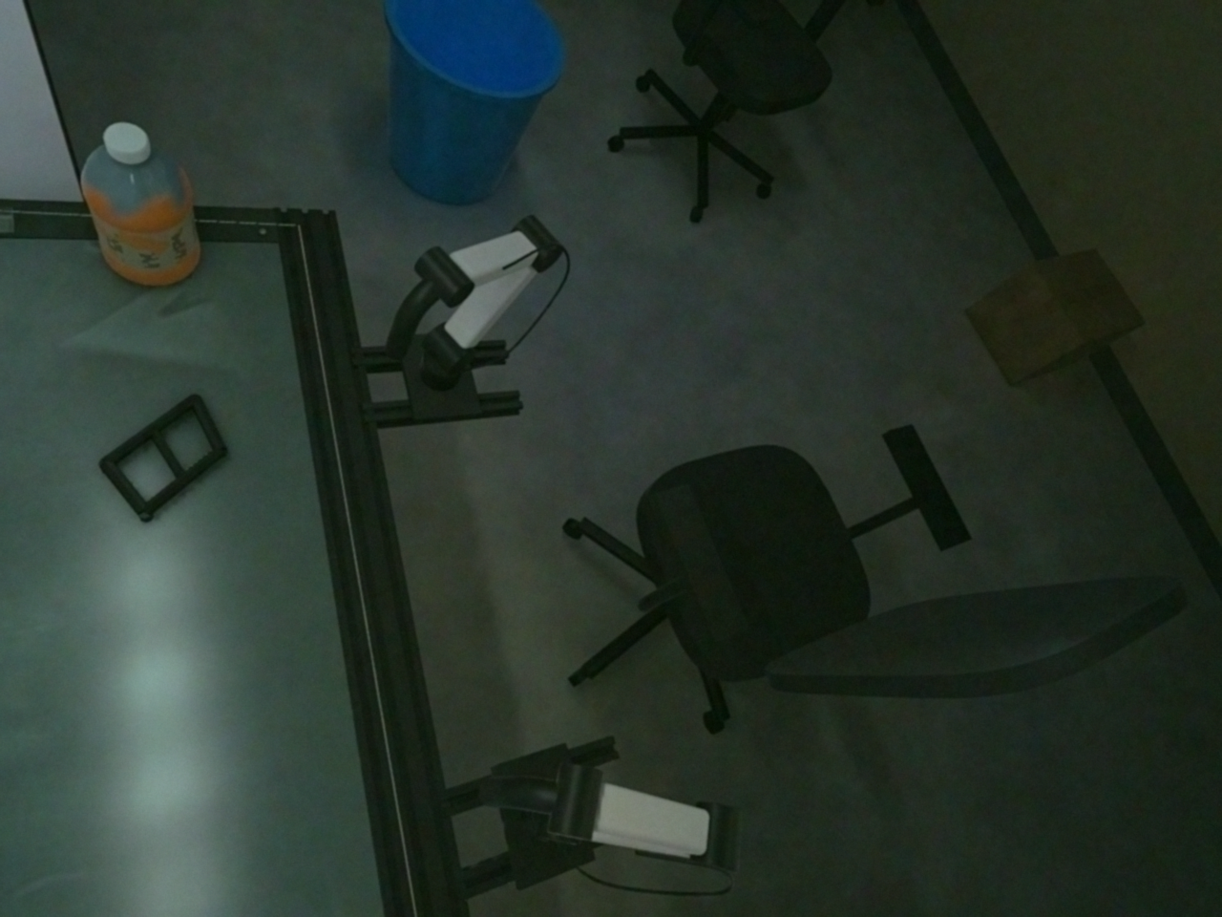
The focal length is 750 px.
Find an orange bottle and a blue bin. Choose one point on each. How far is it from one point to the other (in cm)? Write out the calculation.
Orange bottle: at (137, 198), depth ≈ 86.0 cm
Blue bin: at (448, 149), depth ≈ 199.1 cm
Gap in the image plane ≈ 53.7 cm
Depth gap = 199.1 - 86.0 = 113.1 cm
Straight-line distance = sqrt(gap in the image plane^2 + depth gap^2) = sqrt(53.7^2 + 113.1^2) = 125.2 cm
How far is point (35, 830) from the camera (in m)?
0.739
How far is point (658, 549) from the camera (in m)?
1.455
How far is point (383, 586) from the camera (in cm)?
95.7
